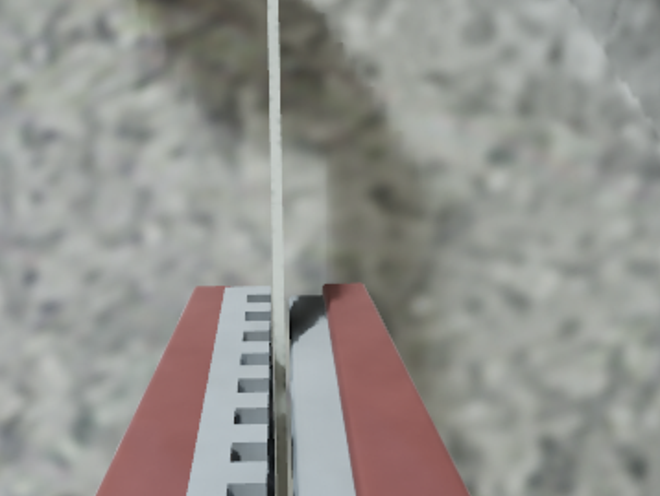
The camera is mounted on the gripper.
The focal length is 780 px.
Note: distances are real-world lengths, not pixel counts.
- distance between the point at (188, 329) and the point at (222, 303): 0.2 inches.
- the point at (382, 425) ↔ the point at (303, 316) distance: 0.8 inches.
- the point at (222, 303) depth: 2.6 inches.
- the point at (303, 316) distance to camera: 2.5 inches.
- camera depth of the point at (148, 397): 1.9 inches.
